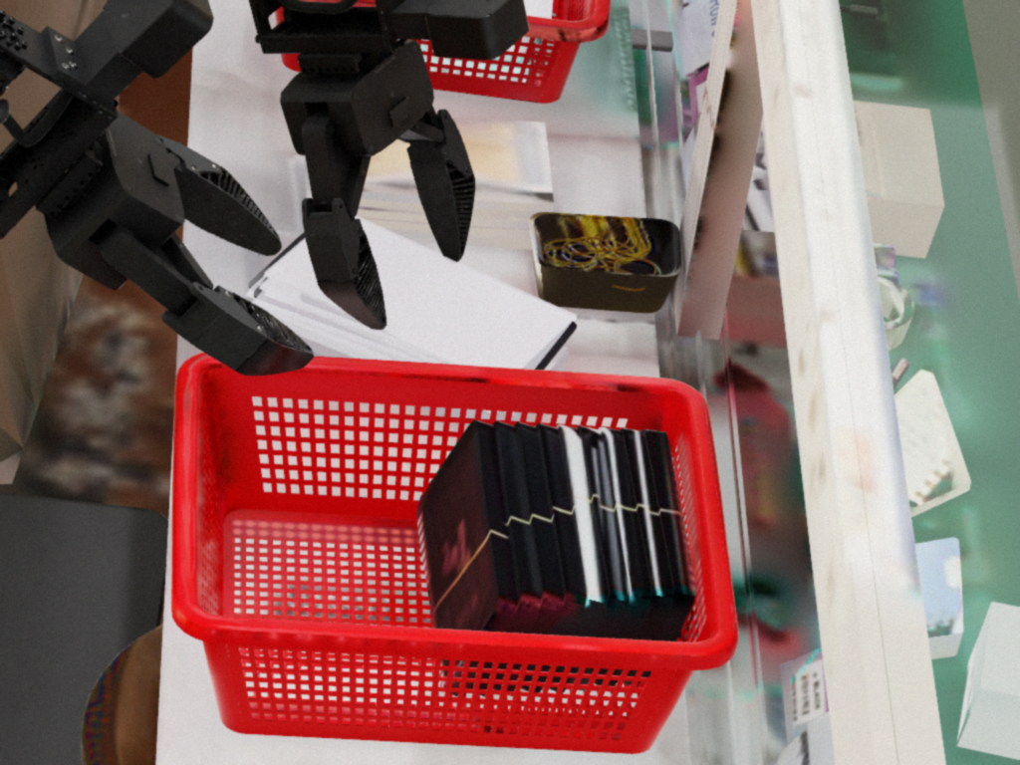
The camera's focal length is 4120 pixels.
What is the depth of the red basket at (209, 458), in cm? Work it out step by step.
Real size ≈ 31.3 cm
Edges: (172, 539), (729, 568)
Size in pixels = √((729 − 172)² + (568 − 539)²) = 558 px
Depth = focal length × real size / size in pixels = 4120 × 31.3 / 558 = 231.1 cm
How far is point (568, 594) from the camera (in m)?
2.318
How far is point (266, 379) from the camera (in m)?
2.419
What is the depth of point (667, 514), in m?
2.375
